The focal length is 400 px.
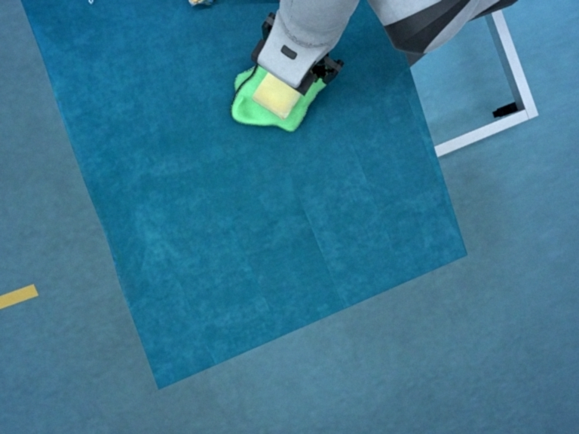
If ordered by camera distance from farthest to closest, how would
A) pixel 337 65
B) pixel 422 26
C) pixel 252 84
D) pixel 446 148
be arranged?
pixel 446 148 → pixel 252 84 → pixel 337 65 → pixel 422 26

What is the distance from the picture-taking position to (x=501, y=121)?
142.5 cm

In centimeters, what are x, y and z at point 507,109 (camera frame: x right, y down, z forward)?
(81.1, -40.0, 149.2)

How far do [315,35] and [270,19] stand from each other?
158 millimetres

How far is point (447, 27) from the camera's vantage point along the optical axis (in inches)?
16.84

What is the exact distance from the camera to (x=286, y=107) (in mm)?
701

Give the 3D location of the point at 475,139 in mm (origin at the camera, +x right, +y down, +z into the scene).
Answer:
(659, -277, 1419)

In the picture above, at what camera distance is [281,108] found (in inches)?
27.55

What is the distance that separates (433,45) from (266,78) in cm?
31.9

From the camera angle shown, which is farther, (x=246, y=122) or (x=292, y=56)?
(x=246, y=122)

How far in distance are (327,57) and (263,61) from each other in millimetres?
137

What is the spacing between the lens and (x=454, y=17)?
0.418 meters

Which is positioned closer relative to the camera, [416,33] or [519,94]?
[416,33]

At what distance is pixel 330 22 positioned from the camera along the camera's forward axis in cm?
43.9

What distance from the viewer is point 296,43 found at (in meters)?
0.507

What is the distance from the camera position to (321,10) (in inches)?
16.33

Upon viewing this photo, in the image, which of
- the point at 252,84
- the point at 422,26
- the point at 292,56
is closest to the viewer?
the point at 422,26

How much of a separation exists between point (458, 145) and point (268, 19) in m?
1.028

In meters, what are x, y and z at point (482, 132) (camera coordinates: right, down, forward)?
(0.683, -0.298, 1.420)

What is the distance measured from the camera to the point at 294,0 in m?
0.423

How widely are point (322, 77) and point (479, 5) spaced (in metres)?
0.391

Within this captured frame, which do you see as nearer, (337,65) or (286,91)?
(337,65)

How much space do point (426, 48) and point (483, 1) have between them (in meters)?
0.470
